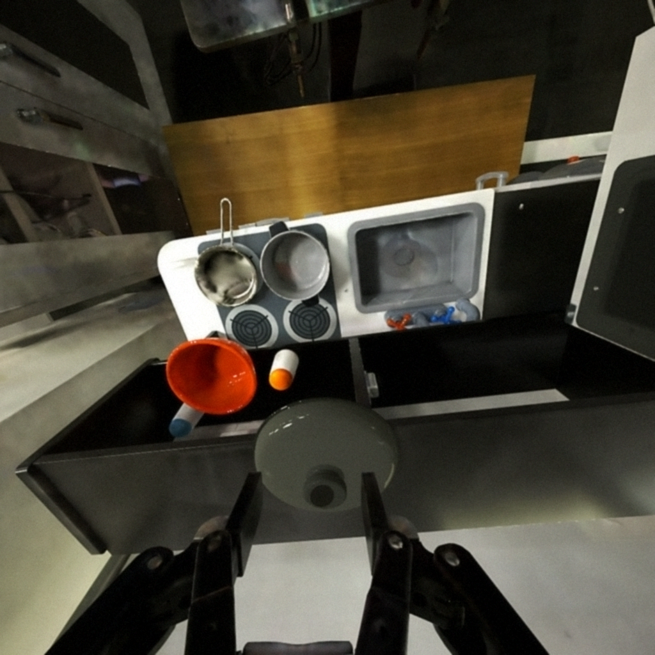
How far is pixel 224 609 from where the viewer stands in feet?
0.234

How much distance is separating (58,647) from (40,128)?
3.152 feet

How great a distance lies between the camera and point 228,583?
0.082m

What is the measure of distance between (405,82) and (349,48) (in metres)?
0.493

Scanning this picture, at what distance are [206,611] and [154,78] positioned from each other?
5.202 ft

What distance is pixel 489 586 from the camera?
80 millimetres

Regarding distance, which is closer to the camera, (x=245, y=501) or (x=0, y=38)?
(x=245, y=501)

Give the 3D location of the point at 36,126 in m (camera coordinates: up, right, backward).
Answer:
(0.457, -0.664, -0.583)

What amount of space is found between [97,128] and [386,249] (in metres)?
0.912

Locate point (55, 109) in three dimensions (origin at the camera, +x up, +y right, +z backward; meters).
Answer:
(0.539, -0.670, -0.632)

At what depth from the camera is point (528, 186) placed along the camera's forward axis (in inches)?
15.63

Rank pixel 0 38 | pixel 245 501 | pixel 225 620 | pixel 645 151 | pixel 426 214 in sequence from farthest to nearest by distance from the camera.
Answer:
pixel 0 38 > pixel 426 214 > pixel 645 151 > pixel 245 501 > pixel 225 620

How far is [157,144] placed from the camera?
1002mm

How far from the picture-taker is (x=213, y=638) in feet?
0.214

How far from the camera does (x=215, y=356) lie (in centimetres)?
36.0

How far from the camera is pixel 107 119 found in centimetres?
78.1

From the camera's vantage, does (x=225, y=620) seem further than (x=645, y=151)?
No

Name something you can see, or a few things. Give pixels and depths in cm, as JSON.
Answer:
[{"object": "orange bowl", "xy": [229, 381], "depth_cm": 37.0}, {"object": "dark grey pot lid", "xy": [346, 441], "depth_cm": 18.4}, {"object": "sink basin", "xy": [396, 253], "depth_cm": 57.2}, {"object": "silver frying pan", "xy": [233, 274], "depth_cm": 52.3}, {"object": "white shaker", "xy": [179, 430], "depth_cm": 34.5}]
